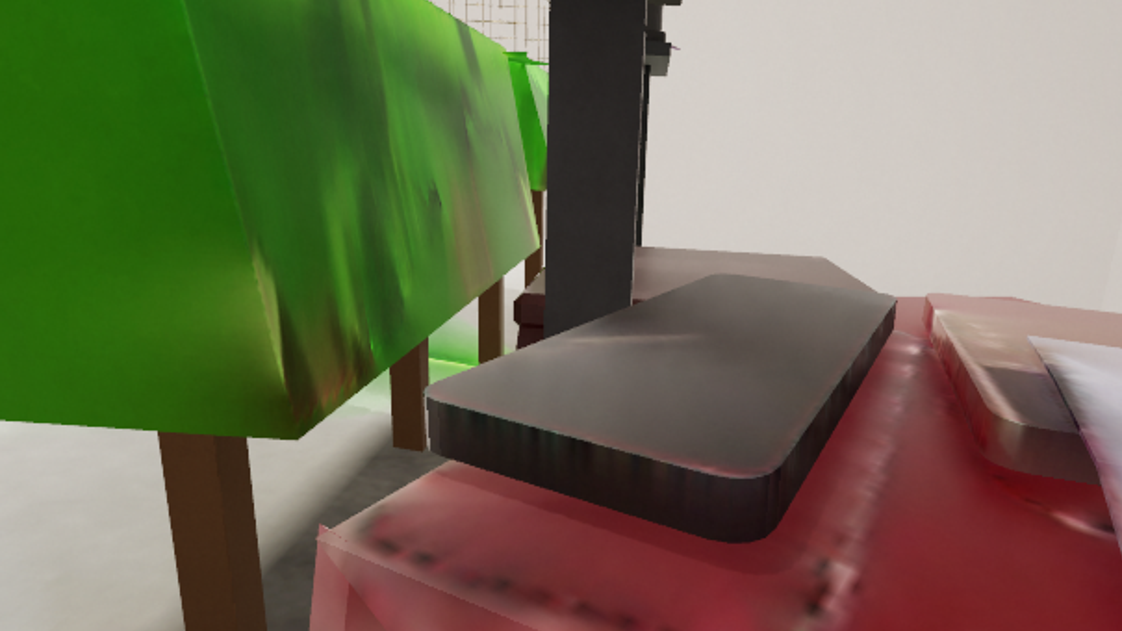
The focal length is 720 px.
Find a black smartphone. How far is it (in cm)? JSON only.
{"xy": [685, 433], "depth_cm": 11.1}
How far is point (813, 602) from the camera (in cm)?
8.8
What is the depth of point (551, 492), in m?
0.11
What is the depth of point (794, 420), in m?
0.12
